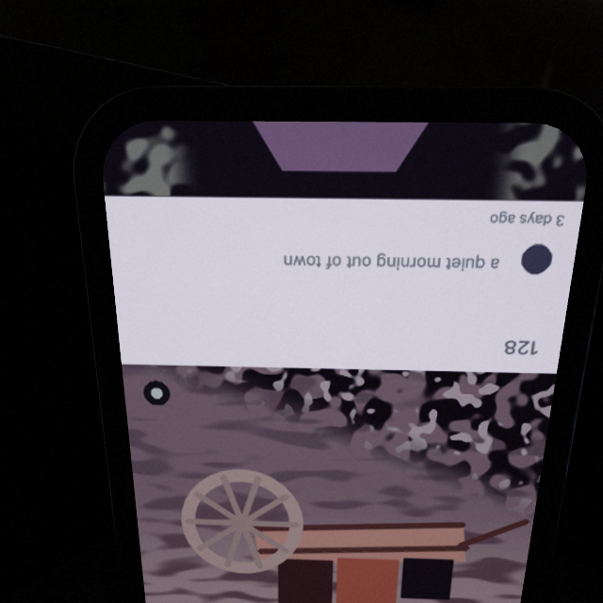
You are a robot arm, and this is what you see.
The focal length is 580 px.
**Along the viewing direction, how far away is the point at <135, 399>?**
9.6 cm

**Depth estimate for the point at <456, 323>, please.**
8.9 cm

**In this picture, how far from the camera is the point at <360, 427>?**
9.6 cm

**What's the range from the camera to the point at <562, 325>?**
8.9 cm

